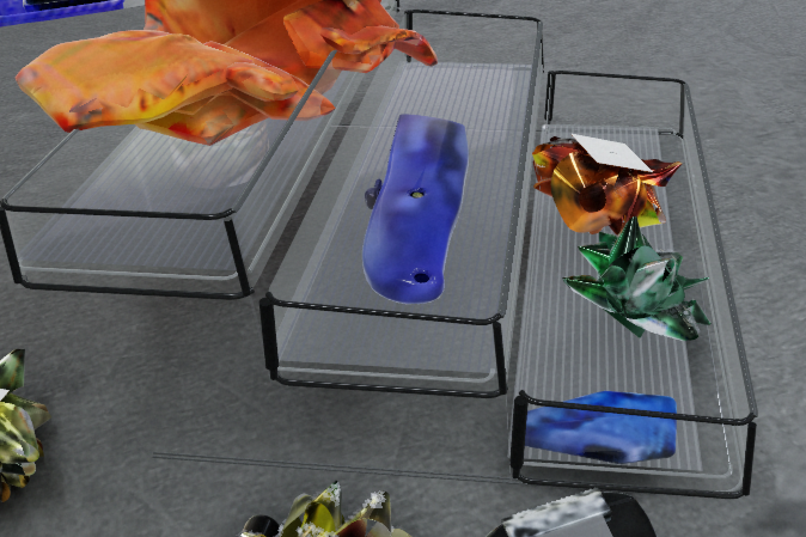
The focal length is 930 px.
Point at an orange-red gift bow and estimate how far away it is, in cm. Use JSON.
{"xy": [609, 183], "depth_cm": 39.3}
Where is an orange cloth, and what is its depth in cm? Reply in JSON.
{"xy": [249, 10], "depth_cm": 42.5}
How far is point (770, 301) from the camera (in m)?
0.387
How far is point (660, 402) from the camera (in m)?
0.314
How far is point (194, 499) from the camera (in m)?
0.303
